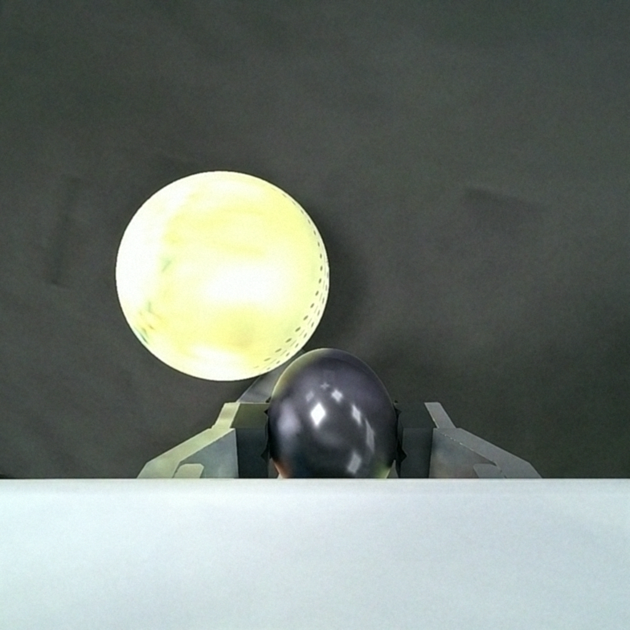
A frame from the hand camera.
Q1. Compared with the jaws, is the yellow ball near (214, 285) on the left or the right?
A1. I'd say left.

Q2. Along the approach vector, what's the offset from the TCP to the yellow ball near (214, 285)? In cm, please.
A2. About 2.0 centimetres along the axis.

